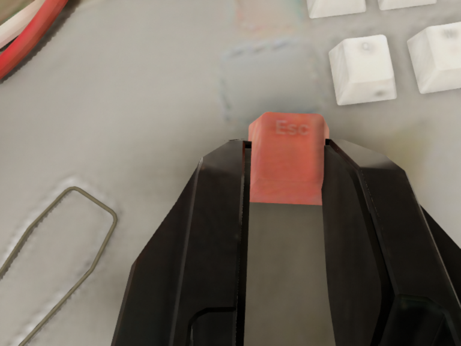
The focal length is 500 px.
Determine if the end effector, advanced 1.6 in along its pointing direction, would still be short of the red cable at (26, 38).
yes
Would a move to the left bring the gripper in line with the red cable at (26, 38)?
yes
